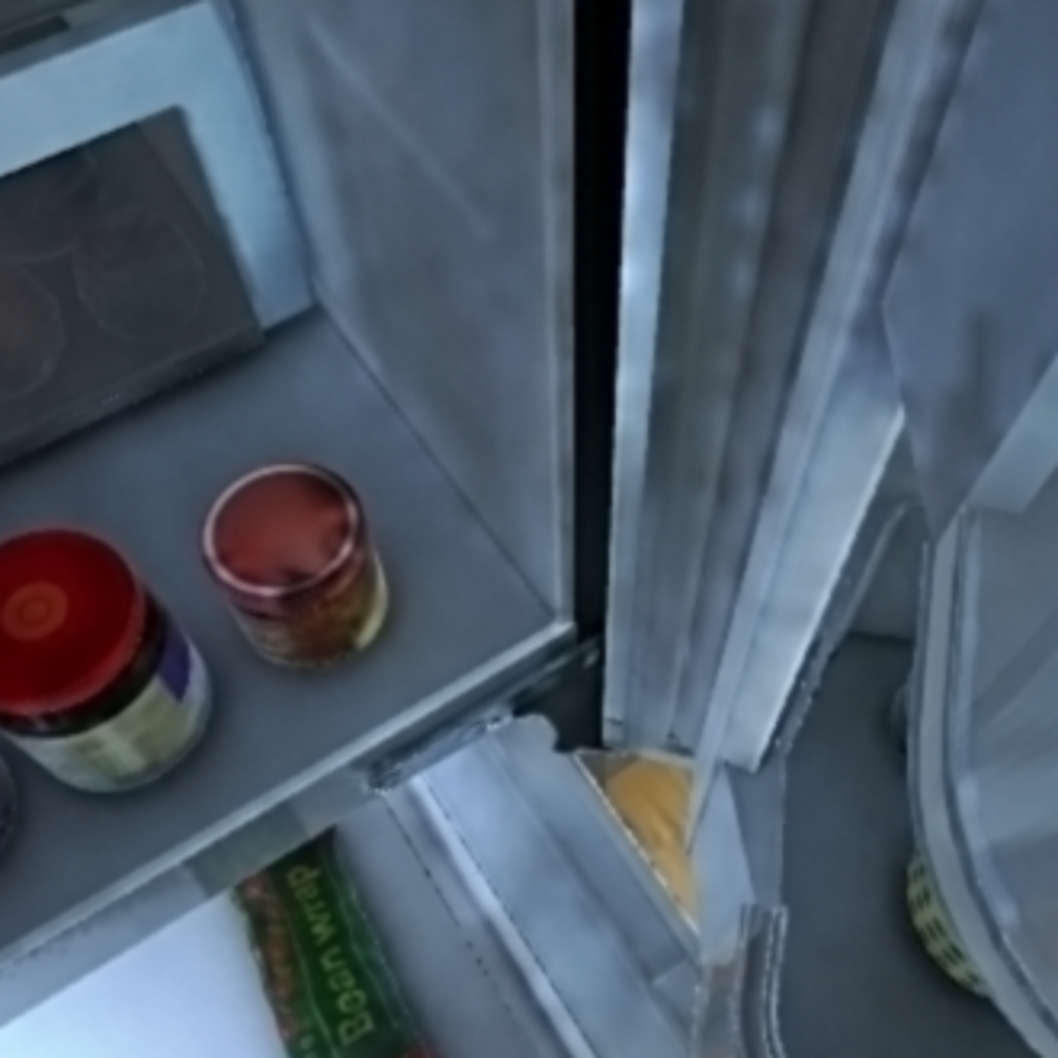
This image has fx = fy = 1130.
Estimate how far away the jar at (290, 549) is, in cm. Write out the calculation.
True size ≈ 8.3 cm
Edges: (251, 471), (345, 660)
Size in pixels = √((345 - 251)² + (660 - 471)²) = 211 px
Distance from the camera = focal length · true size / size in pixels = 1130 · 8.3 / 211 = 44.5 cm
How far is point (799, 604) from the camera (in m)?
0.220
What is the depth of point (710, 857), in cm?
34.8
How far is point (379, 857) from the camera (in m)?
0.618
